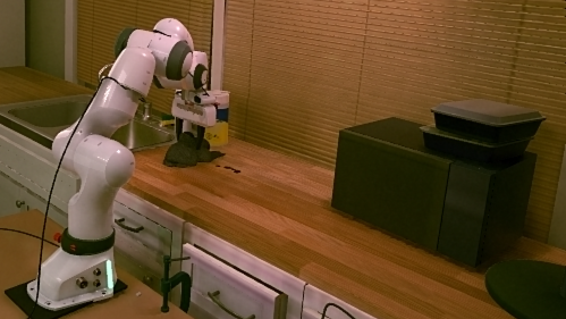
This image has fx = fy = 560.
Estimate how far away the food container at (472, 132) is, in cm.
135.5
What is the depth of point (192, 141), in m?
2.01
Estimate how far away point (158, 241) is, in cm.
168.7
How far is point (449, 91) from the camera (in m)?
1.69
